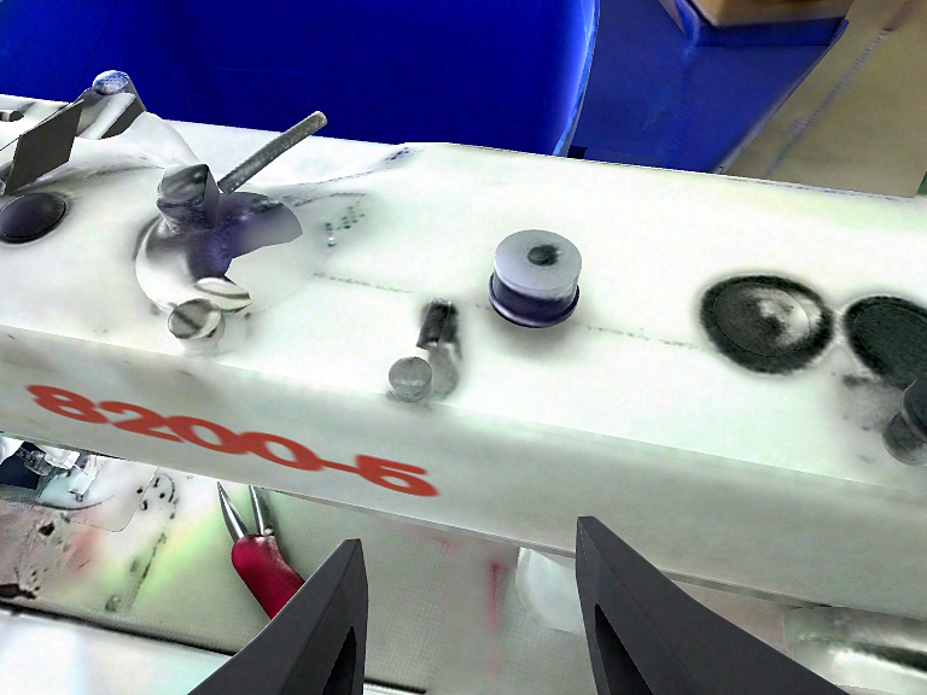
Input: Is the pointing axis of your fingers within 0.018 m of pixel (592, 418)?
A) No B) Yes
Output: A)
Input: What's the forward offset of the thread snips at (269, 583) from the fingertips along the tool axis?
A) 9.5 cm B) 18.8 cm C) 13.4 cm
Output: B)
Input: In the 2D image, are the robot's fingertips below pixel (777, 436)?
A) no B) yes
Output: B)
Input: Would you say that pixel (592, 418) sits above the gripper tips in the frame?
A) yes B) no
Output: A)
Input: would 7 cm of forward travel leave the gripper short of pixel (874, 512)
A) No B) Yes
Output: A)
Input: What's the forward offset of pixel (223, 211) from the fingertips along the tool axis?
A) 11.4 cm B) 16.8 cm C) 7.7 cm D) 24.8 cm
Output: A)
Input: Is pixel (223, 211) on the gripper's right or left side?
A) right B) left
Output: B)
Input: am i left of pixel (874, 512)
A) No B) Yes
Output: B)
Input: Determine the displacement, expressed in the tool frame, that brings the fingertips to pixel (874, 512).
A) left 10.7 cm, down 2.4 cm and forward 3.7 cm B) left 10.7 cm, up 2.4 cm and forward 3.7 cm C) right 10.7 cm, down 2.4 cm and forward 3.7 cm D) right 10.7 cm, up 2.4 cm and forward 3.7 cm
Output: C)
